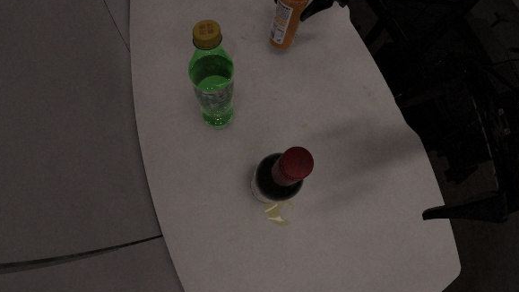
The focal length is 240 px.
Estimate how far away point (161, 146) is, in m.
0.417
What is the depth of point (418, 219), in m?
0.460
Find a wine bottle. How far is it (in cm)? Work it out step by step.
Pixel: (261, 188)
Edge pixels: (259, 163), (287, 199)
Size in pixels = √((287 - 259)² + (199 - 163)²) = 46 px
True size ≈ 5.5 cm
Distance from the camera = focal length · true size / size in pixels = 240 · 5.5 / 46 = 28.7 cm
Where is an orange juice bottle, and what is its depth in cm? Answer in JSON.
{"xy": [284, 34], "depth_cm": 44.1}
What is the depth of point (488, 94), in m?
0.145
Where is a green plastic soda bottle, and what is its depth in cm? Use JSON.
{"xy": [220, 84], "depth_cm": 29.3}
